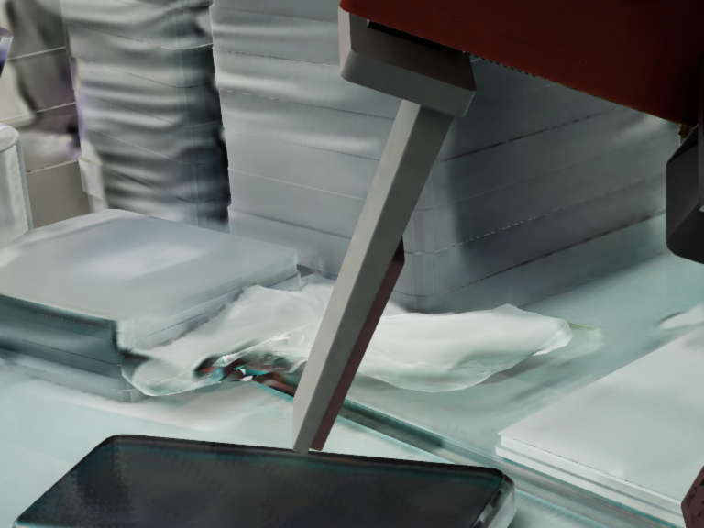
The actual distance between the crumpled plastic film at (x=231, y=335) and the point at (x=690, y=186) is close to 385 mm.
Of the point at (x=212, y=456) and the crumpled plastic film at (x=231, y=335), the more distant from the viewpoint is the crumpled plastic film at (x=231, y=335).
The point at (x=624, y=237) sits 777 mm from the camera.
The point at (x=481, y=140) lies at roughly 703 mm from the camera.
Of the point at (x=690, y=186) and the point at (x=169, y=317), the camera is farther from the point at (x=169, y=317).
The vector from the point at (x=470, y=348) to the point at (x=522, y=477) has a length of 68 mm.
